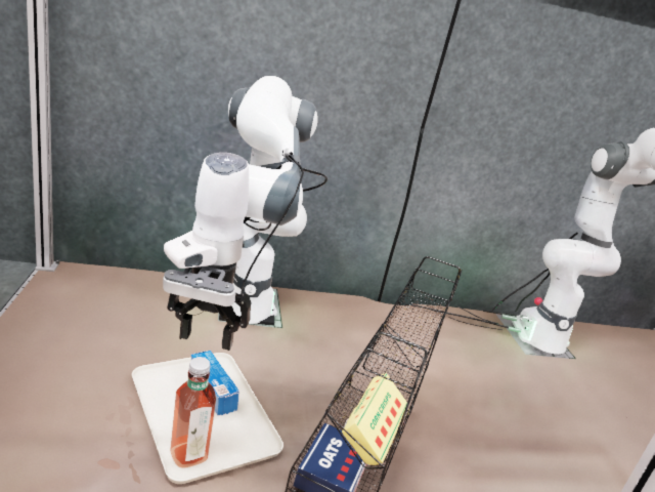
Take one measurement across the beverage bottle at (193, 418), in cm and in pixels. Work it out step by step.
True size ~ 8.0 cm
Endpoints: (173, 416), (212, 420)
Size in the image = sqrt((212 - 173)**2 + (420 - 416)**2) = 39 px
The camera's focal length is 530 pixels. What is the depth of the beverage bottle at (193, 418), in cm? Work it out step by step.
Depth = focal length * true size / size in the image = 530 * 8.0 / 39 = 108.7 cm
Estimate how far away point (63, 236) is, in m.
1.744
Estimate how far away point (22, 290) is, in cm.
155.5
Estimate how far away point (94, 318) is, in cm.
150.4
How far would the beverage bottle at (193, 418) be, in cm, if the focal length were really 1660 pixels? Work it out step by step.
Depth = focal length * true size / size in the image = 1660 * 8.0 / 39 = 340.5 cm
